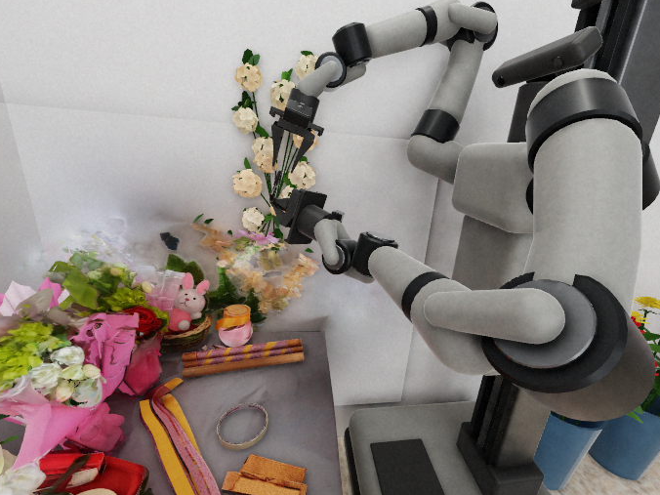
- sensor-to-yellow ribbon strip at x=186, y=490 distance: 16.2 inches
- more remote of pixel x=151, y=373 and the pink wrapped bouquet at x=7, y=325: pixel x=151, y=373
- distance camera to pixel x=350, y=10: 25.0 inches
